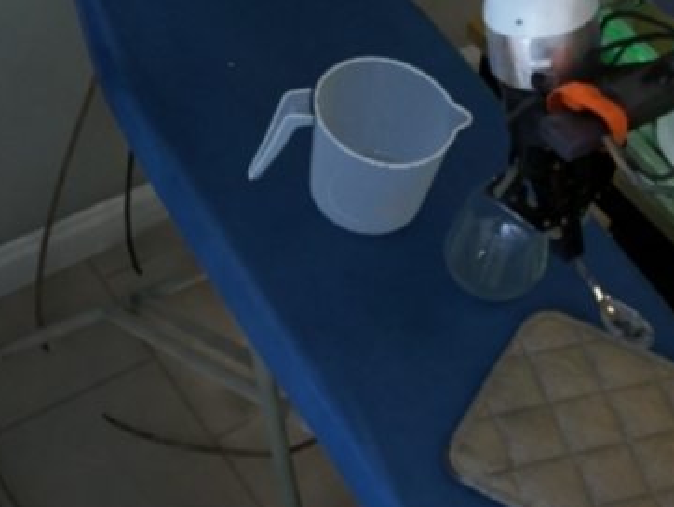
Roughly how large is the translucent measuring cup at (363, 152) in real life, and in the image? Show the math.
Actual size ≈ 15.9 cm
Edges: (327, 215), (414, 67)
Size in pixels = sqrt((414 - 327)^2 + (215 - 67)^2) = 172 px
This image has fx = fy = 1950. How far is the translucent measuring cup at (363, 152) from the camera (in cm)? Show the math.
Depth = focal length * actual size / size in pixels = 1950 * 15.9 / 172 = 180.3 cm
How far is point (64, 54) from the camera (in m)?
2.569
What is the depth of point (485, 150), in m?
1.901
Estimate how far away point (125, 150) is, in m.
2.789
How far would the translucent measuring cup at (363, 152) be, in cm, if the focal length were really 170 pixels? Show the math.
Depth = focal length * actual size / size in pixels = 170 * 15.9 / 172 = 15.7 cm
